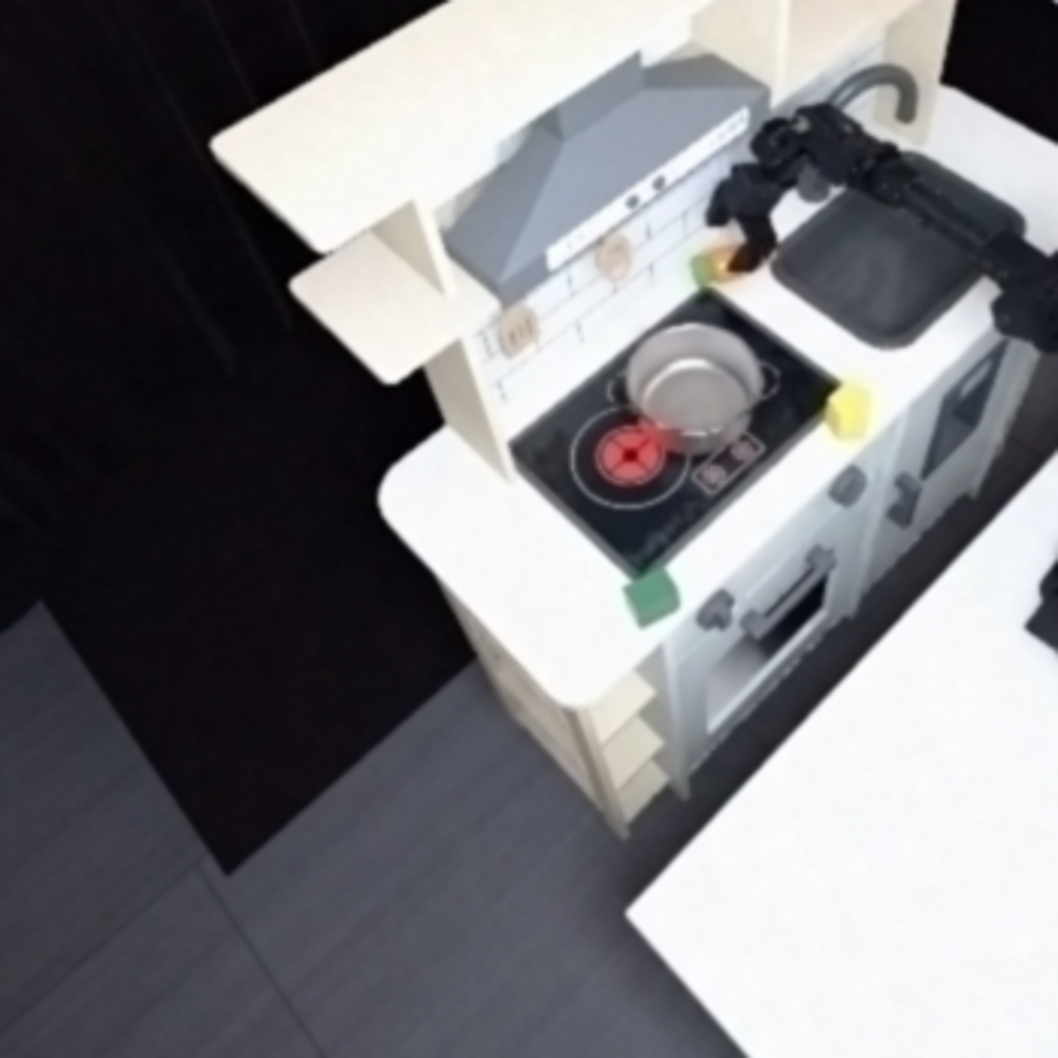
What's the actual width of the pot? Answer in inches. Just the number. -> 4.9
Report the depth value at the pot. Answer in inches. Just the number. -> 38.7
